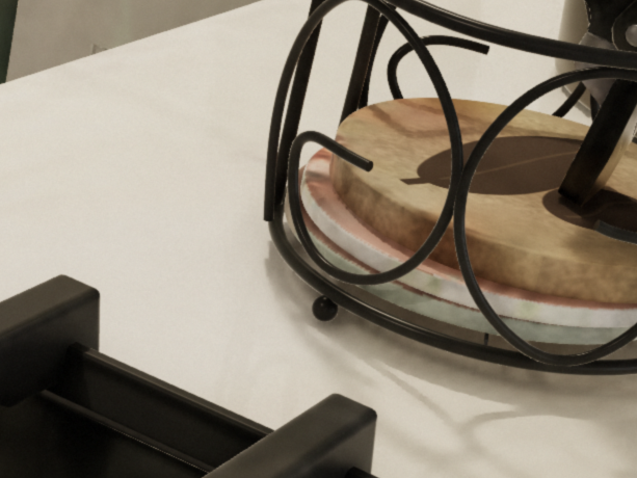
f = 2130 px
[request] Which lies at the greater depth: the coaster holder seen at (536, 361) or the black stovetop seen at (61, 357)?
[reply] the coaster holder
[request] What's the distance to point (496, 50) from the camera position (cm)?
[reply] about 70.1 cm
[request] Can you tell how far point (496, 473) is from the camera (cm)?
[reply] about 43.5 cm
[request] Check whether the distance from the camera to point (60, 171) is below 30 cm.
[reply] nope
